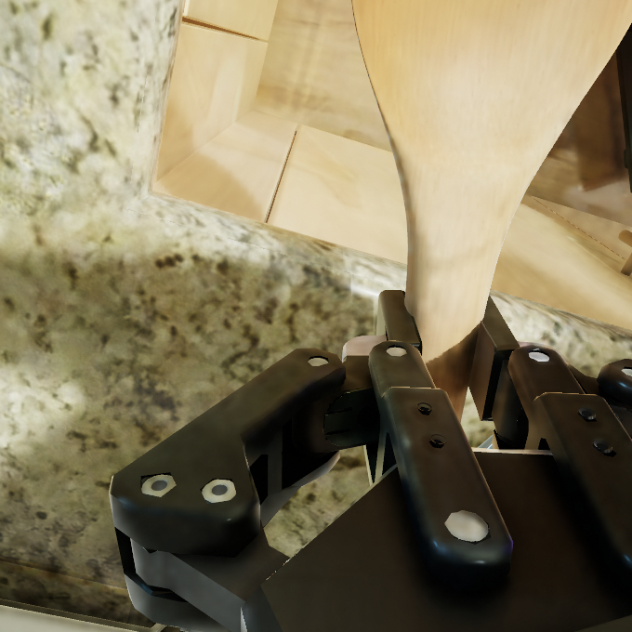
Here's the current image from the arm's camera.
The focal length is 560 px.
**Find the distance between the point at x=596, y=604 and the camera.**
~2.8 inches

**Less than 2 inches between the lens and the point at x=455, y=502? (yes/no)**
no

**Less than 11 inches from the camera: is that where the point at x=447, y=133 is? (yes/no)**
yes

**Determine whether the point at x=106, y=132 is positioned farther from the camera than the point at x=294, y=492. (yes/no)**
yes

